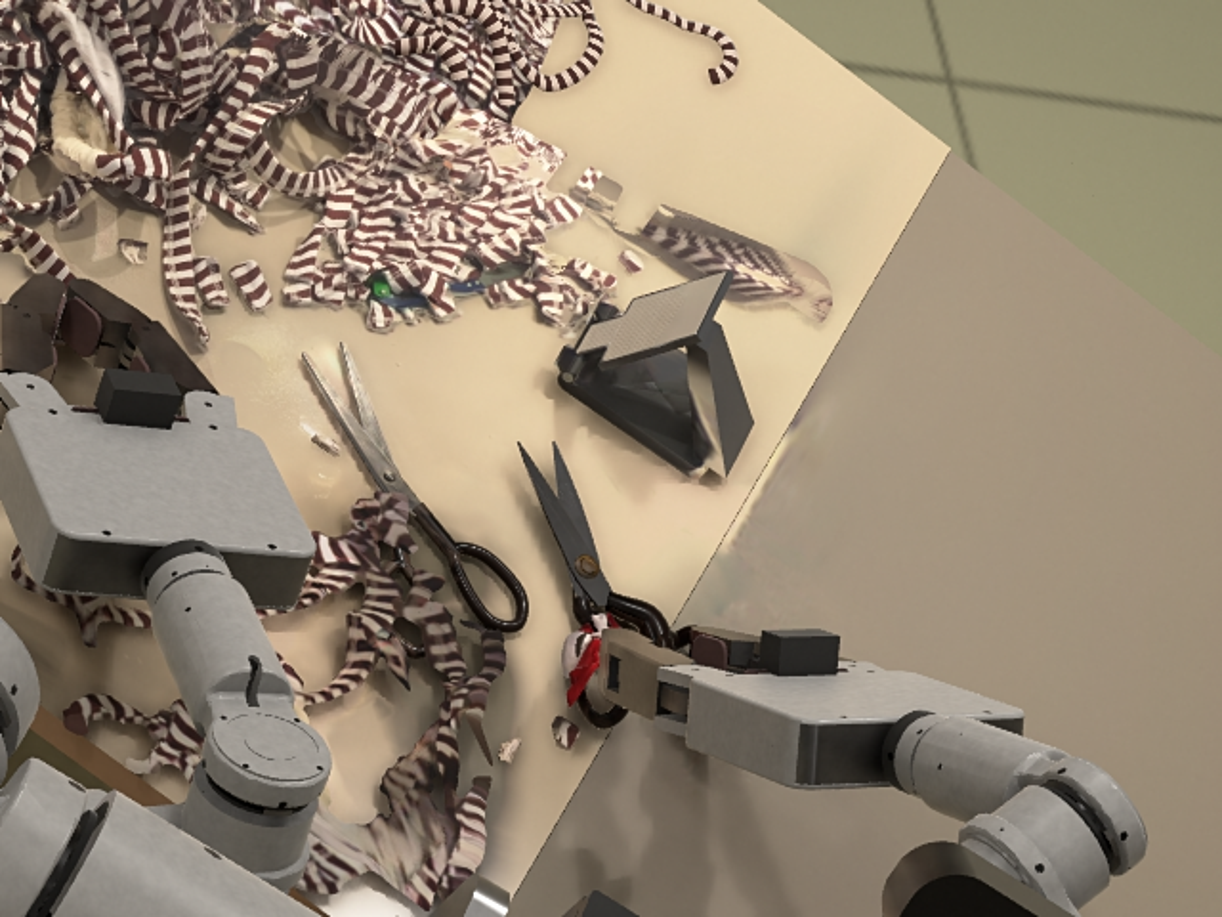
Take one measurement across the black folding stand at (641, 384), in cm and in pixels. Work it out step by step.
Actual size ≈ 10.7 cm
Edges: (569, 394), (736, 372)
Size in the image = √((736 − 569)² + (394 − 372)²) = 168 px
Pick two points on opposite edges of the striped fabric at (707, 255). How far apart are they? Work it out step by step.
Actual size ≈ 18.5 cm
Edges: (584, 204), (830, 307)
Size in the image = √((830 − 584)² + (307 − 204)²) = 267 px
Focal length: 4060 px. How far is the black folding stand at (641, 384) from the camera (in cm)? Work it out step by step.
Depth = focal length × actual size ÷ size in the image = 4060 × 10.7 ÷ 168 = 258.6 cm
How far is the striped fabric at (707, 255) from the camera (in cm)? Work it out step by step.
Depth = focal length × actual size ÷ size in the image = 4060 × 18.5 ÷ 267 = 281.3 cm
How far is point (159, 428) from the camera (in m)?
2.28
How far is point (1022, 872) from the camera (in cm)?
203.7
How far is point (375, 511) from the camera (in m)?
2.45
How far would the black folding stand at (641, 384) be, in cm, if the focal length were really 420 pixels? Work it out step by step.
Depth = focal length × actual size ÷ size in the image = 420 × 10.7 ÷ 168 = 26.8 cm
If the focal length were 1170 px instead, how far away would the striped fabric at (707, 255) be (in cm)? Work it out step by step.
Depth = focal length × actual size ÷ size in the image = 1170 × 18.5 ÷ 267 = 81.1 cm
